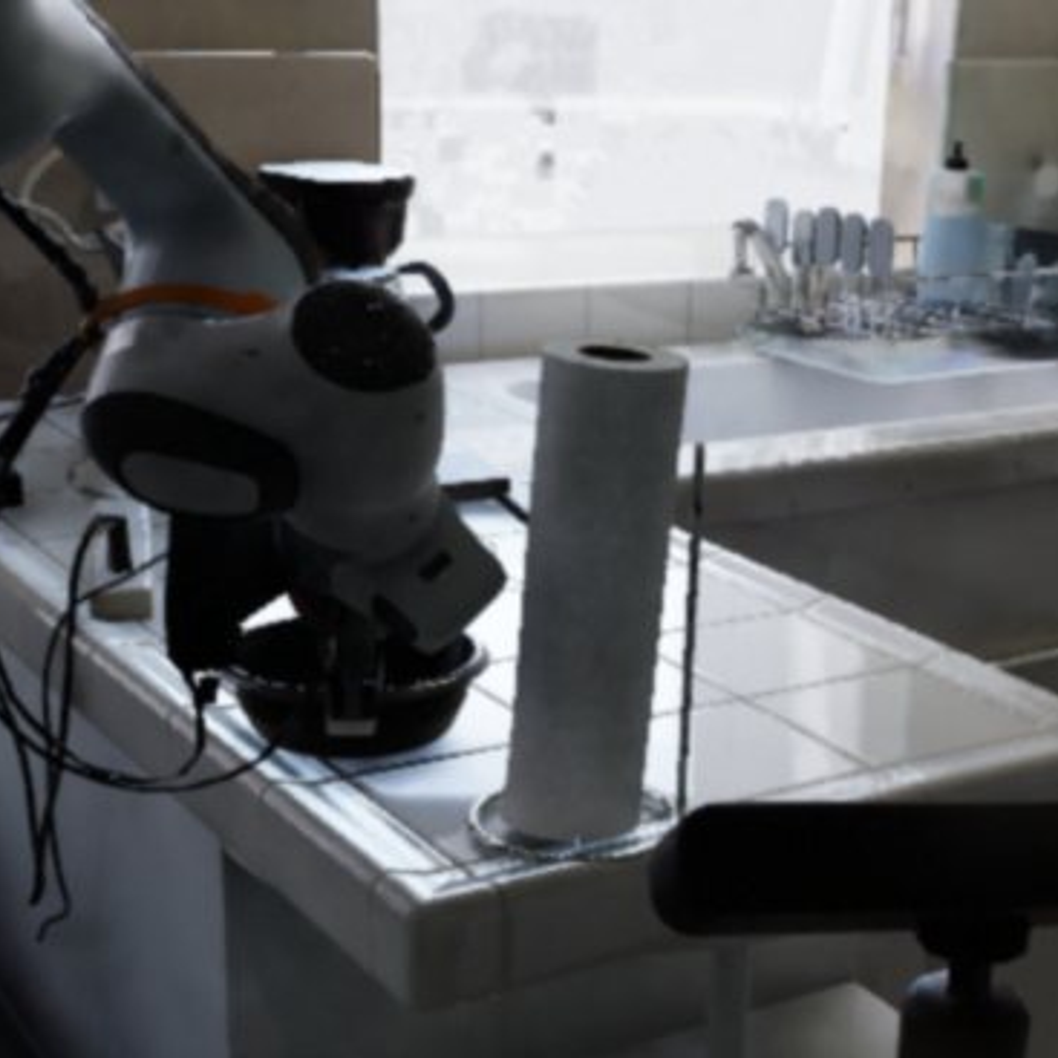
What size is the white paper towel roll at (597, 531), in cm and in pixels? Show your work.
True size ≈ 29.1 cm
Endpoints: (567, 841), (617, 340)
Size in the image = √((617 - 567)² + (841 - 340)²) = 503 px
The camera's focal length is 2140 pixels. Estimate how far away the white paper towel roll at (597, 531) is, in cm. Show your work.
Distance = focal length · true size / size in the image = 2140 · 29.1 / 503 = 123.8 cm
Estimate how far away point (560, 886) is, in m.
1.213
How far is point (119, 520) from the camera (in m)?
1.638
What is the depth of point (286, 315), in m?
1.040
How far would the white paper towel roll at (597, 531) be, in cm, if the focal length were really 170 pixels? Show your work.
Distance = focal length · true size / size in the image = 170 · 29.1 / 503 = 9.8 cm
